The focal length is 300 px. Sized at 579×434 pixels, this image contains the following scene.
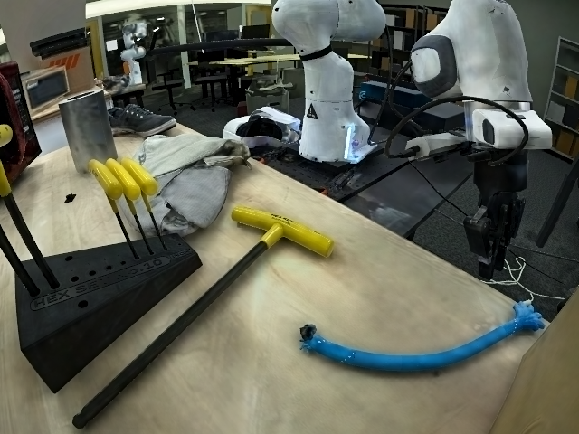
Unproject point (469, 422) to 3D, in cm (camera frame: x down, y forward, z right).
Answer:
(15.0, 15.2, 13.2)

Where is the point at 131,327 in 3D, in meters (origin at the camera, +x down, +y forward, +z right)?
(0.100, 0.228, -0.142)

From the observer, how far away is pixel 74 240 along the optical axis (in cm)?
32.8

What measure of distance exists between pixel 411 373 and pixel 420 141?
25.8cm

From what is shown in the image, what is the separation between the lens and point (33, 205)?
1.337ft

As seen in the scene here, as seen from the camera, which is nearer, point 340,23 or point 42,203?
point 42,203

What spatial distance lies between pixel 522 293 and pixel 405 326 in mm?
1627

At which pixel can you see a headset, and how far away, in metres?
(248,134), 0.842 metres

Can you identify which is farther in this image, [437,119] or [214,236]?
[437,119]

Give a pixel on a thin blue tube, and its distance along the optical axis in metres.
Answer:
(441, 360), 0.189 metres

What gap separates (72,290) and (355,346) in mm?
250

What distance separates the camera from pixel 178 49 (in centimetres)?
92.6

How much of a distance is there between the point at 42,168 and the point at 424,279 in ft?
2.71

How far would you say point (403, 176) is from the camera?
726mm

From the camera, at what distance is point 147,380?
18.8 cm

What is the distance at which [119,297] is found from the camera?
22.0cm

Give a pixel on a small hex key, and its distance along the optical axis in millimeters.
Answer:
[95, 169], 205 millimeters

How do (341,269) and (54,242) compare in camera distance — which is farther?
(54,242)

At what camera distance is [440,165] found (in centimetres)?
79.8

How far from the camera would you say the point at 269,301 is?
26.1cm
